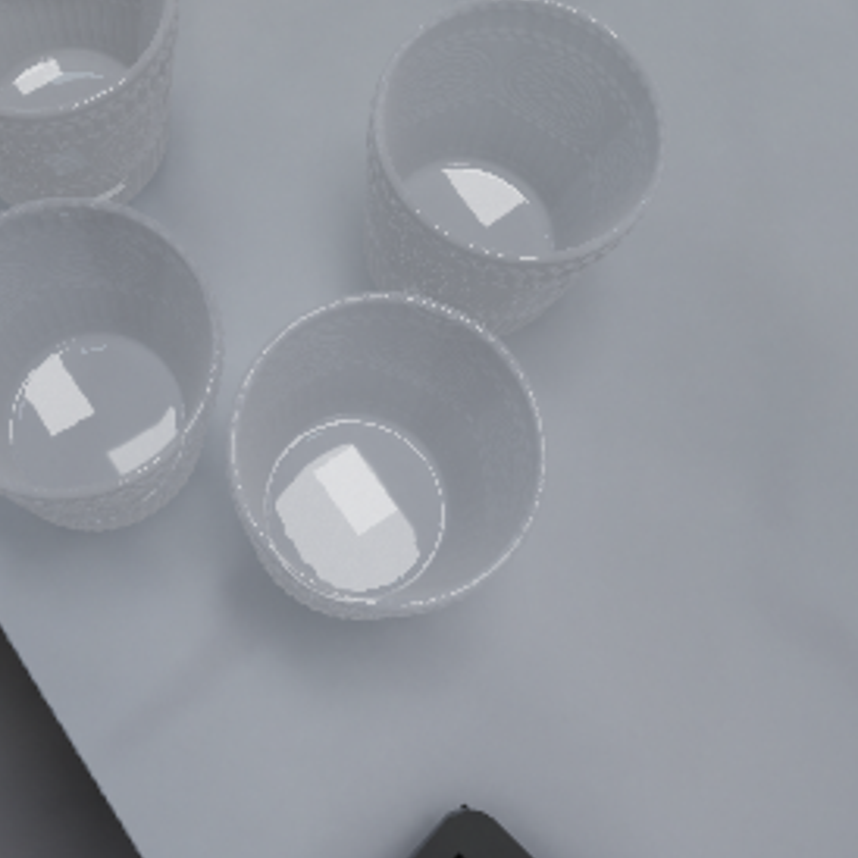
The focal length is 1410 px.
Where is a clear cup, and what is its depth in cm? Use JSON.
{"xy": [57, 311], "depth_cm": 42.2}
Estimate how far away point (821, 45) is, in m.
0.49
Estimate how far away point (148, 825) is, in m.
0.40
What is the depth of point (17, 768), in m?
0.76
